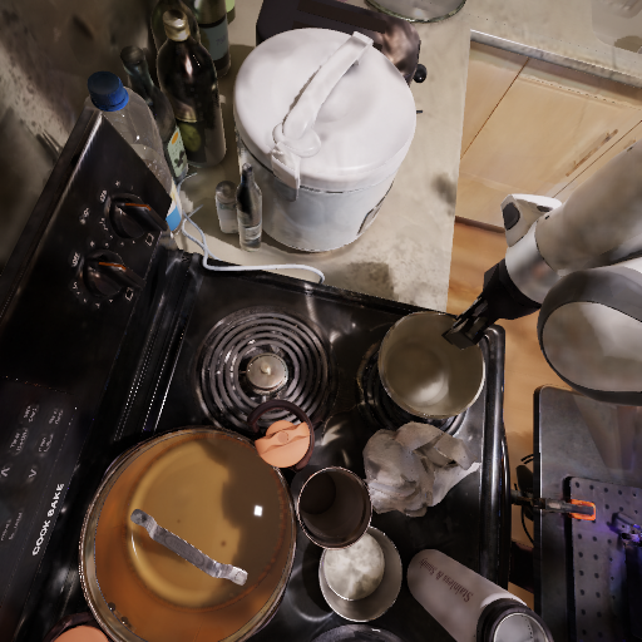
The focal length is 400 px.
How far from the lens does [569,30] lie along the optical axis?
1.049 m

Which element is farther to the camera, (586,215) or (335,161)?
(335,161)

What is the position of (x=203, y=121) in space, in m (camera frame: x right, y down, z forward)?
(-0.194, -0.331, 0.667)

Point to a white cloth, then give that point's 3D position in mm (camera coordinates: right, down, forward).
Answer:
(393, 457), at (94, 178, 528)

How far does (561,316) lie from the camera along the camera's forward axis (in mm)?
290

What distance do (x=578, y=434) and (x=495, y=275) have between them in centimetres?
42.3

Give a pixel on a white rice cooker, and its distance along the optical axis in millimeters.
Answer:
(292,117), 501 millimeters

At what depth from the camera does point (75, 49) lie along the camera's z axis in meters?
0.481

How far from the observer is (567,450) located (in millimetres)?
692

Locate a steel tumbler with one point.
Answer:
[341, 503]

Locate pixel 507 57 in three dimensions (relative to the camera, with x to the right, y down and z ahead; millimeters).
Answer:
(501, -710, 1084)

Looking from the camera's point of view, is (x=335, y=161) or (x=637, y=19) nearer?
(x=335, y=161)

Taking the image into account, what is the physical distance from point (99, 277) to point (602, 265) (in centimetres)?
46.7

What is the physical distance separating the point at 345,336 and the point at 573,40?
103.6 cm

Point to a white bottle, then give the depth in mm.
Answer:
(434, 572), 502 mm

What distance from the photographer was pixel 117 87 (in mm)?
472

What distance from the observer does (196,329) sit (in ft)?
2.079

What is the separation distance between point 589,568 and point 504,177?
1.291 metres

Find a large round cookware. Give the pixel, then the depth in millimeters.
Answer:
(191, 566), 405 millimeters

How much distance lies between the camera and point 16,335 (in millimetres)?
335

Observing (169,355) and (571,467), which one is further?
(571,467)

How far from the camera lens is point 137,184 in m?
0.451

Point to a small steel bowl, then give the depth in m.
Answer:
(361, 589), 0.555 m
